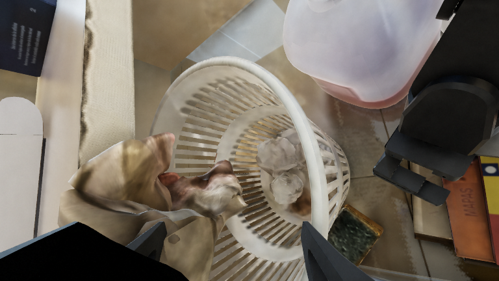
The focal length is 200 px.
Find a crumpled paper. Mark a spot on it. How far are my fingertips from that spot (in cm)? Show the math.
Where the fingertips would meet: pixel (234, 228), depth ≈ 12.3 cm
Crumpled paper: pixel (294, 185), depth ≈ 39.2 cm
Forward = object depth − fingertip depth = 39.2 − 12.3 = 26.9 cm
Right of the fingertips ≈ 9.7 cm
Down from the fingertips ≈ 3.5 cm
Total distance = √(forward² + right² + down²) = √(26.9² + 9.7² + 3.5²) = 28.8 cm
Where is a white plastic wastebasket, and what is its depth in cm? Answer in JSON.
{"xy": [181, 104], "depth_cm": 29.5}
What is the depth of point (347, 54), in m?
0.21
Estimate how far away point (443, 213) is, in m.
0.27
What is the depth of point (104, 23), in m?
0.17
